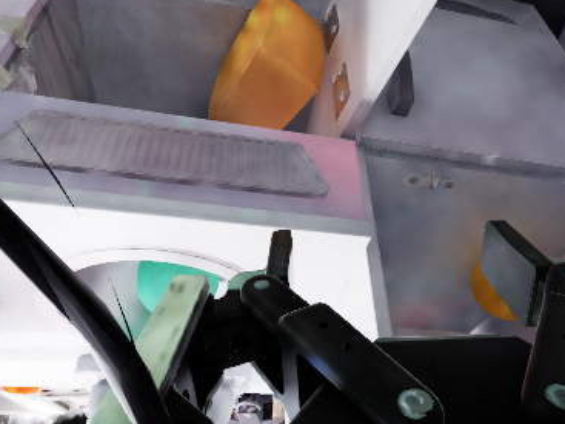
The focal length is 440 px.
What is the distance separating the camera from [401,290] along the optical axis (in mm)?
474

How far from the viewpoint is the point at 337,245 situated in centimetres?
25.9

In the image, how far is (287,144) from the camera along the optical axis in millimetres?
291

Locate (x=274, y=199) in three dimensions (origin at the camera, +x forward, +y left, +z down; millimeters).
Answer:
(265, 4, -7)

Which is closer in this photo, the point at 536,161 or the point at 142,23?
the point at 536,161

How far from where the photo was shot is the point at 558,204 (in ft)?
1.181

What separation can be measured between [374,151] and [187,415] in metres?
0.273

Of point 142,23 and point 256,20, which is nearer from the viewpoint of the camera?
point 256,20

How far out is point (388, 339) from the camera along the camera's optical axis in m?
0.100

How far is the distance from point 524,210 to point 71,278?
0.383 meters

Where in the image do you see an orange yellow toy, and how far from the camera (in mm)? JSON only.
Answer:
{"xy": [265, 59], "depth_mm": 346}

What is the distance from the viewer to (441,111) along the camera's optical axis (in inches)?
13.83

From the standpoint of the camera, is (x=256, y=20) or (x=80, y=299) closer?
(x=80, y=299)

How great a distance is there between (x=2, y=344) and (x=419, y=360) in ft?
1.261

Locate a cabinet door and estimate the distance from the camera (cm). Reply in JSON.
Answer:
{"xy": [368, 10], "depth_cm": 31.8}

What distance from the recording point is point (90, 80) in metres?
0.480

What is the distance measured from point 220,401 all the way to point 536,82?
41.7 centimetres

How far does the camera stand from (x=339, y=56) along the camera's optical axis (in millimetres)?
360

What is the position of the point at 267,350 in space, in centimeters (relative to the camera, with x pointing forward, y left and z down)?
(12.2, 0.4, 3.9)
